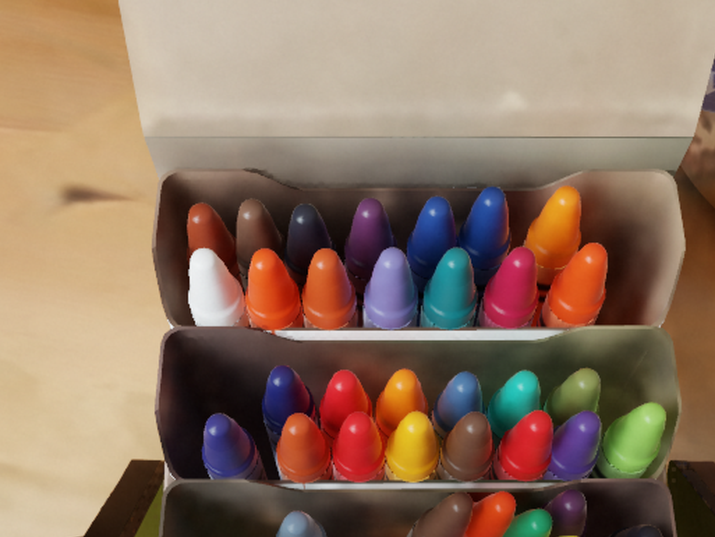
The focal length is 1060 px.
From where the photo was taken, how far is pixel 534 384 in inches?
5.63

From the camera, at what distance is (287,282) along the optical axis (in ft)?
0.476

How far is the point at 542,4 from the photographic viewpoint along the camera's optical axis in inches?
5.04

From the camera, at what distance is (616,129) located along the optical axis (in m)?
0.141

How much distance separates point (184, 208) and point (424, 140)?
0.125ft

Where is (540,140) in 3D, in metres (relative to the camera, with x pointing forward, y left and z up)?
(0.142, -0.024, 0.017)

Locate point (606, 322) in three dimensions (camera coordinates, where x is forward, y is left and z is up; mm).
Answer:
(184, -43, -9)

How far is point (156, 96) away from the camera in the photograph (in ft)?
0.452

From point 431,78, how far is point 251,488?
6.3 centimetres

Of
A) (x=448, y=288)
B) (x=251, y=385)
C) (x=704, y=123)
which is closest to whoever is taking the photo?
(x=448, y=288)

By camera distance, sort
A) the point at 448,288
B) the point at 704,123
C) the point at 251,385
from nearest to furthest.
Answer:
the point at 448,288
the point at 251,385
the point at 704,123

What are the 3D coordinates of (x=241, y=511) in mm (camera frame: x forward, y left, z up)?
(163, 18, -37)

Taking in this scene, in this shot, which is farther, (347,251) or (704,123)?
(704,123)

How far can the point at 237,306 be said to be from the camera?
0.149 meters

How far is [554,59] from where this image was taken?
13.3cm

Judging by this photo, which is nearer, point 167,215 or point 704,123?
point 167,215

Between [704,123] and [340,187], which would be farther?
[704,123]

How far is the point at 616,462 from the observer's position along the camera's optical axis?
0.495ft

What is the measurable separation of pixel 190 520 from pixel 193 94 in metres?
0.067

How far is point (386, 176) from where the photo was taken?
150mm

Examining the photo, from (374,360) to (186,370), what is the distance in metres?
0.028

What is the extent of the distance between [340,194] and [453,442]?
0.039 meters

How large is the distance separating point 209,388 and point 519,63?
0.072 m
